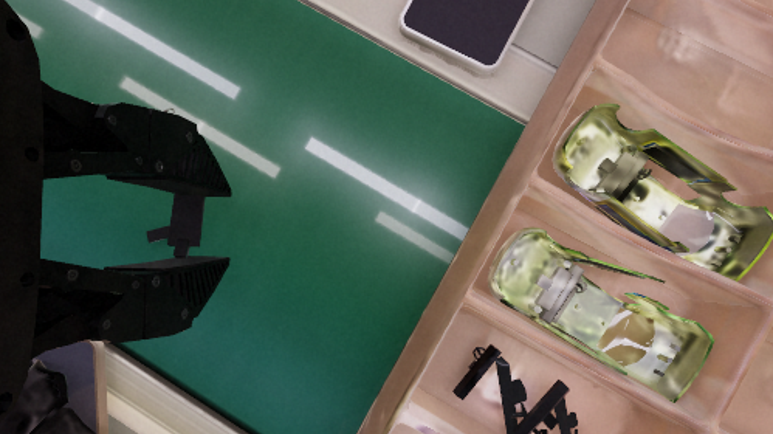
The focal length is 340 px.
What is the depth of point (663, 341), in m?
0.221
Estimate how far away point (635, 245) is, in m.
0.205
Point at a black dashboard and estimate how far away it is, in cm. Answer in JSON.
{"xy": [561, 409], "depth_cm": 22.6}
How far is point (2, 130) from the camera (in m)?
0.061
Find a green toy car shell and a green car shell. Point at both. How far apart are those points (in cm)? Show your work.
Green toy car shell: at (615, 149), depth ≈ 22.7 cm
Green car shell: at (649, 351), depth ≈ 22.2 cm
Offset in the image plane ≈ 13.3 cm
Depth offset = 22.7 - 22.2 = 0.5 cm
Distance = √(offset in the image plane² + depth offset²) = √(13.3² + 0.5²) = 13.3 cm
